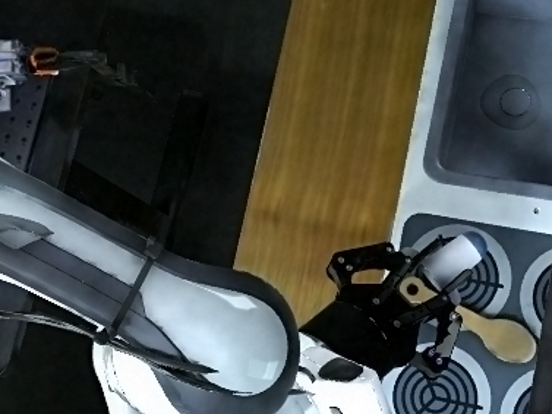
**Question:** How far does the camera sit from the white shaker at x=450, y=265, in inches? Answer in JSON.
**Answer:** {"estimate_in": 31.2}

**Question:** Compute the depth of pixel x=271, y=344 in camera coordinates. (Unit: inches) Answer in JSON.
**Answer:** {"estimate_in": 21.8}

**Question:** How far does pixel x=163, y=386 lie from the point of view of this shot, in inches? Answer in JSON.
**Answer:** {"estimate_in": 21.6}

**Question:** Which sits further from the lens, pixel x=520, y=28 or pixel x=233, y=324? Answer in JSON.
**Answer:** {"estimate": "pixel x=520, y=28"}

